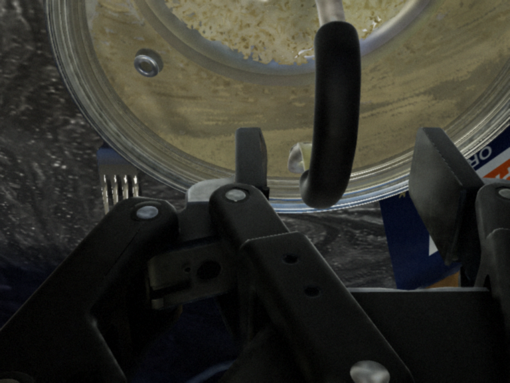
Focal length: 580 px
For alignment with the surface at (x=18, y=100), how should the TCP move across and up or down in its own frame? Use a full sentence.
To center the surface at (x=18, y=100) on the tool axis, the gripper moves 6.1 in left and 1.9 in down.
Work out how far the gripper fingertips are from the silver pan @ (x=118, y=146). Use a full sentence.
Measured from the fingertips, the silver pan @ (x=118, y=146) is 3.8 in away.
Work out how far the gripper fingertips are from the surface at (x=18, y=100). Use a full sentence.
Measured from the fingertips, the surface at (x=18, y=100) is 9.2 in away.
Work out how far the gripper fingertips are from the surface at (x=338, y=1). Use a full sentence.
Measured from the fingertips, the surface at (x=338, y=1) is 1.7 in away.
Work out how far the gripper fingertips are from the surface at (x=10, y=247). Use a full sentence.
Measured from the fingertips, the surface at (x=10, y=247) is 13.7 in away.
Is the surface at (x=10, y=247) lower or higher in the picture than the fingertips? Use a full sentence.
In the picture, the surface at (x=10, y=247) appears lower than the fingertips.
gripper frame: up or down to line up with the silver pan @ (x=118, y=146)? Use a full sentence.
For pointing at the silver pan @ (x=118, y=146), the required vertical shift in gripper coordinates is down.
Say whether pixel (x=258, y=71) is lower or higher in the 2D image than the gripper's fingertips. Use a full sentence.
In the 2D image, pixel (x=258, y=71) appears higher than the gripper's fingertips.
